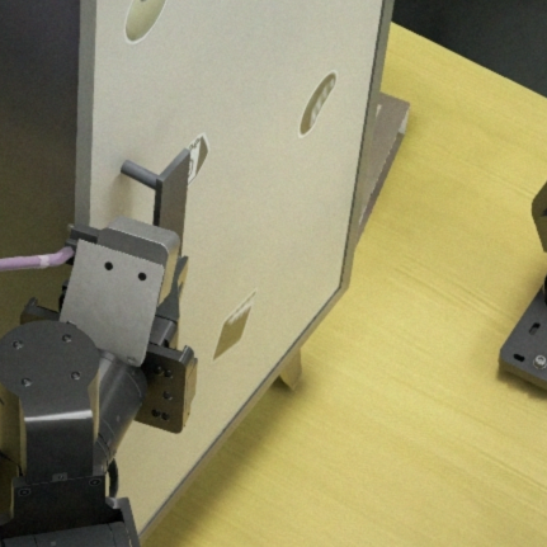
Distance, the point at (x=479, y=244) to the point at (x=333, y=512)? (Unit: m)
0.32
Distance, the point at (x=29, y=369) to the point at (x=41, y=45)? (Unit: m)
0.17
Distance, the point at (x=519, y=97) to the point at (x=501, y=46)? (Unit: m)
0.48
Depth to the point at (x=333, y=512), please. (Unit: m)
2.03
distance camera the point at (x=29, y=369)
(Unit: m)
1.34
